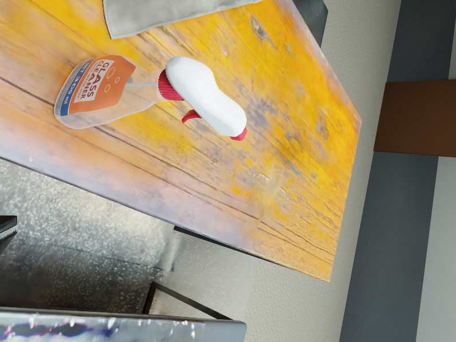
- Can you tell me the distance from the gripper's fingers to the clear spray bottle at (118, 97) in mm?
- approximately 199 millimetres
- If the end effector wanted to touch pixel (175, 160), how should it shift along each of its own axes in mm?
- right by 20 millimetres, then down by 71 millimetres, then forward by 435 millimetres
- What is the projected distance from the fingertips to pixel (135, 19) along the approach direction in mm?
- approximately 357 millimetres
